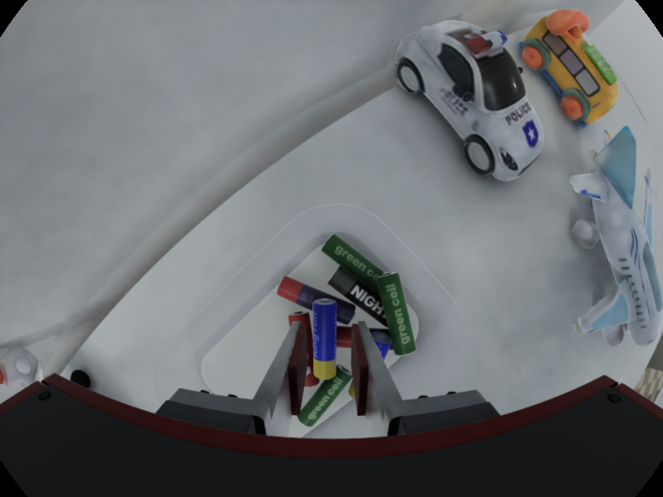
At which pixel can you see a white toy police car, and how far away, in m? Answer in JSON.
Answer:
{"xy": [471, 62], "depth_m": 0.127}

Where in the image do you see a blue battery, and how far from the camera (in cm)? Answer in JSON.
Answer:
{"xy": [327, 314], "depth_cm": 14.7}

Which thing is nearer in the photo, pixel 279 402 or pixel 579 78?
pixel 279 402

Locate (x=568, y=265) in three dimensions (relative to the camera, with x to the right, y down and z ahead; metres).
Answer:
(0.214, 0.015, 0.178)

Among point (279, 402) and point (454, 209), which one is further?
point (454, 209)

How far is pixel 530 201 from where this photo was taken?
18.2 cm

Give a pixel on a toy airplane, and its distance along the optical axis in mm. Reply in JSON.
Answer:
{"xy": [636, 248], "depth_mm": 120}

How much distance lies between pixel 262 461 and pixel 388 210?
0.546 ft

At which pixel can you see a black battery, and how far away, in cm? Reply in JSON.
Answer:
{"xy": [350, 283], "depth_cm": 16.2}

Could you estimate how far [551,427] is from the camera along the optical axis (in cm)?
3.3

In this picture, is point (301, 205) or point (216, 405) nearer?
point (216, 405)

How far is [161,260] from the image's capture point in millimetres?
179

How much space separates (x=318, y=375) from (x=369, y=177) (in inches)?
5.31

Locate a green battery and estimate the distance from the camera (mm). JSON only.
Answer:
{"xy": [391, 307], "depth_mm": 148}

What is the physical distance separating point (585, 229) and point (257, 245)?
270 mm

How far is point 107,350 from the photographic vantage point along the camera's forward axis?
17.3 cm

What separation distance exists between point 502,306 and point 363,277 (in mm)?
116

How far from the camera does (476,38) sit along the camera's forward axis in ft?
0.38

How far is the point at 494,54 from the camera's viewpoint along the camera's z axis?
0.12 metres

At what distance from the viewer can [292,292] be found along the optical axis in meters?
0.16

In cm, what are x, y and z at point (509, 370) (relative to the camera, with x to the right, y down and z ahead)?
(14.6, 10.0, 17.2)

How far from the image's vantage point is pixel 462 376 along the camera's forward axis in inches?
6.78
